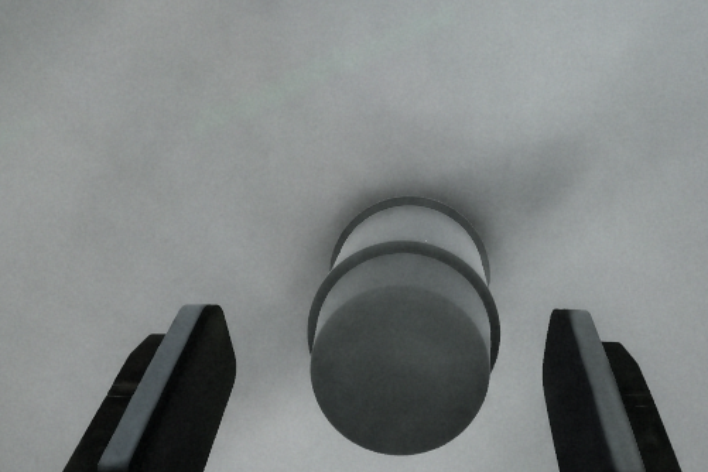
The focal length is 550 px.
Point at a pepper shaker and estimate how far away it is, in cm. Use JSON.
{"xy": [433, 325], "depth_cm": 8.4}
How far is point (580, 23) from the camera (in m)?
0.14
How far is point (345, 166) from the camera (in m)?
0.15
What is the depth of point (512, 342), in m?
0.16
